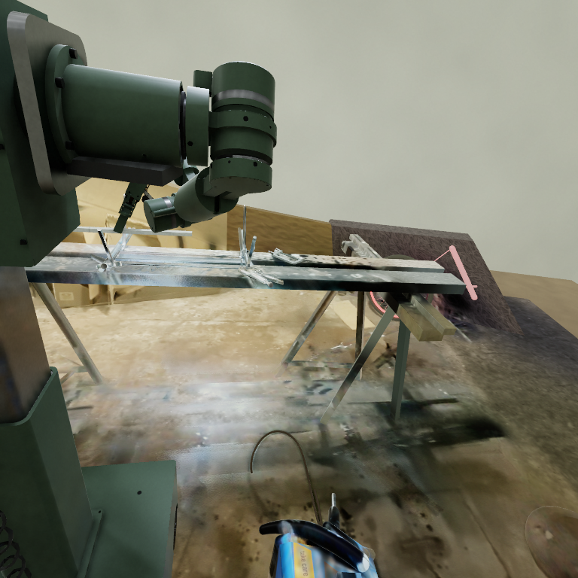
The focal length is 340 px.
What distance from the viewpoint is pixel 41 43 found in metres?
0.36

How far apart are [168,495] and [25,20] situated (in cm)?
112.1

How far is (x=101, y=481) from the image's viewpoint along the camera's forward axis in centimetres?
103.3

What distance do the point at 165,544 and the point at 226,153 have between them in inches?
39.44

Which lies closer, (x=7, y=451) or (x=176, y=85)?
(x=176, y=85)

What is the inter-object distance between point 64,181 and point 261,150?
24.8 centimetres

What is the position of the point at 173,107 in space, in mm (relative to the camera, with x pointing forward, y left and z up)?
(413, 140, 220)

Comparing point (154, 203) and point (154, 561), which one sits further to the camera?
point (154, 561)

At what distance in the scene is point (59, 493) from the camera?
2.322 feet

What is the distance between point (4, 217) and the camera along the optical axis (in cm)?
39.9

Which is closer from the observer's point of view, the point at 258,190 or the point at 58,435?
the point at 258,190

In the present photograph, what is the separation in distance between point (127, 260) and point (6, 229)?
674 millimetres

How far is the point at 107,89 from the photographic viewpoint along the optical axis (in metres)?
0.40

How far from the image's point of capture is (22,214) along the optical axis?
40.3 centimetres

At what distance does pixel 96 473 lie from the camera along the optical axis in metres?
1.05

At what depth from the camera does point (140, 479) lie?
3.457 feet

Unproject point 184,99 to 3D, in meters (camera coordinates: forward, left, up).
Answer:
(0.446, 0.136, 0.247)
